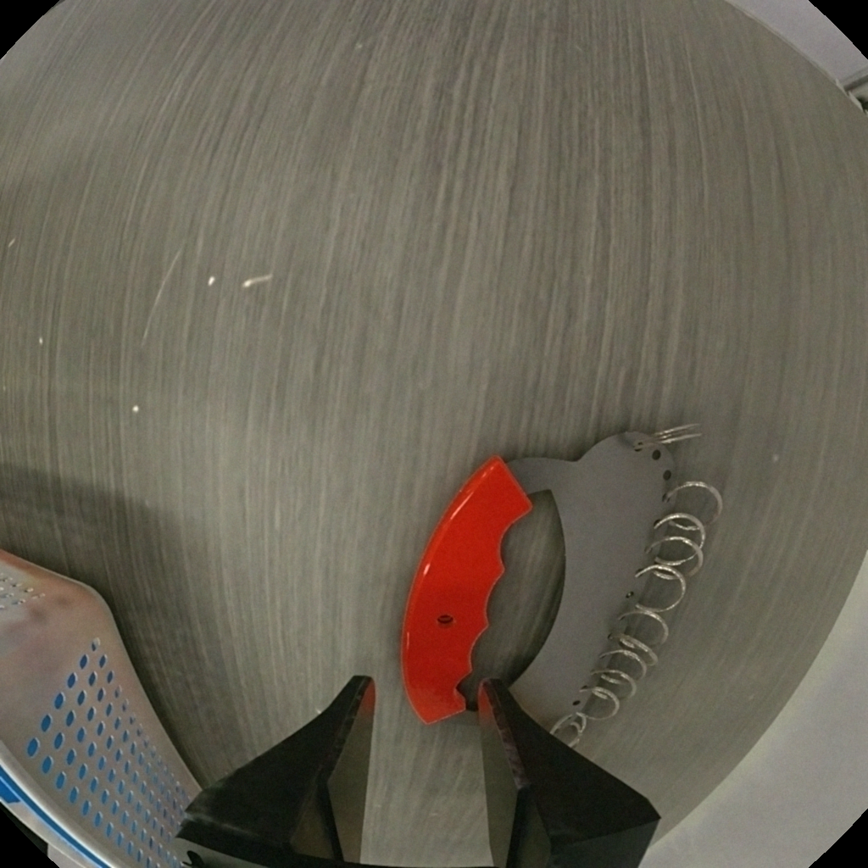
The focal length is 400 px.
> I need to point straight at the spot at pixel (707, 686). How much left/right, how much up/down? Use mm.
152 millimetres to the right, then 38 millimetres down
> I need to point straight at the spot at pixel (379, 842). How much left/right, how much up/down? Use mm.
38 millimetres to the left, then 193 millimetres down
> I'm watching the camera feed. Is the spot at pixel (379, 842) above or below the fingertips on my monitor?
below
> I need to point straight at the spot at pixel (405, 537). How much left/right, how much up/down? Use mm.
8 millimetres to the left, then 63 millimetres up
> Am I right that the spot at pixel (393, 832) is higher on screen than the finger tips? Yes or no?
no
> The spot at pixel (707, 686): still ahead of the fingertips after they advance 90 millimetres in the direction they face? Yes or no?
no
